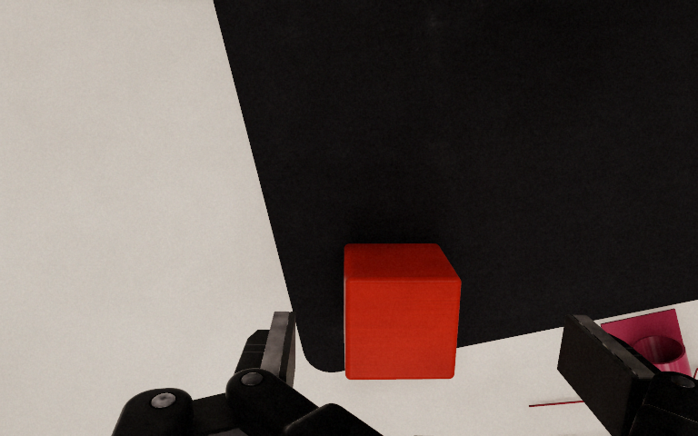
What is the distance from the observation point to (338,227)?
242 mm

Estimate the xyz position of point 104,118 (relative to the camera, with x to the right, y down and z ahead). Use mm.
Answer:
(-118, -48, 227)

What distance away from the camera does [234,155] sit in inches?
9.19

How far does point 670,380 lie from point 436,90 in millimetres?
154

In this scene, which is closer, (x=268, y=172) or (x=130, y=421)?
(x=130, y=421)

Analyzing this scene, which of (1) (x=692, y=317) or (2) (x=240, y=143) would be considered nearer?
(2) (x=240, y=143)

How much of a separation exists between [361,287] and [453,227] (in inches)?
2.82

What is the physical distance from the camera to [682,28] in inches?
8.67

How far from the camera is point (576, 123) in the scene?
0.758 feet

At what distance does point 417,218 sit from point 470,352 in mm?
86

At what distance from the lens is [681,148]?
23.5 cm

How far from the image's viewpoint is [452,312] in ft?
0.66

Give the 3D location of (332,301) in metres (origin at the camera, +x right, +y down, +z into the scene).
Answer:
(-0.009, 0.045, 0.253)

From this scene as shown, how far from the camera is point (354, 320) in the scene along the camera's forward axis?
20.1cm

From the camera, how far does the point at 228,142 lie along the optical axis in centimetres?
23.2

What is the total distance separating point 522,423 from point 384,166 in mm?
175

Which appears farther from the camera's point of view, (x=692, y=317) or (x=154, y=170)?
(x=692, y=317)
